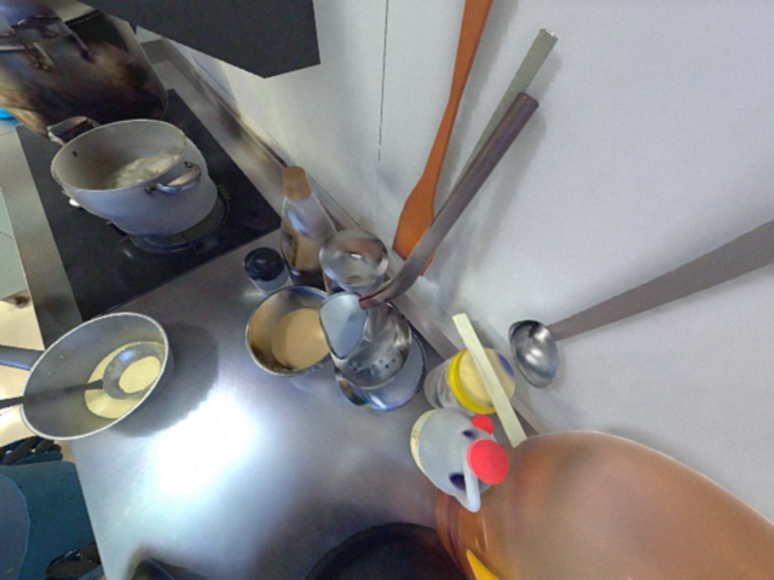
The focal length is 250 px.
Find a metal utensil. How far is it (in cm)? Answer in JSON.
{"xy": [352, 324], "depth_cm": 34.7}
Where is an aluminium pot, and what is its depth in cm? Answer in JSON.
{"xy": [148, 173], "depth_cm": 53.0}
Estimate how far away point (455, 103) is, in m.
0.201
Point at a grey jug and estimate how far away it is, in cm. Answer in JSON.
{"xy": [440, 445], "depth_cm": 27.7}
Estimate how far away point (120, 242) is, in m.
0.545
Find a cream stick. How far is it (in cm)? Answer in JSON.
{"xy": [463, 330], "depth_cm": 32.9}
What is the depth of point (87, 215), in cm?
57.1
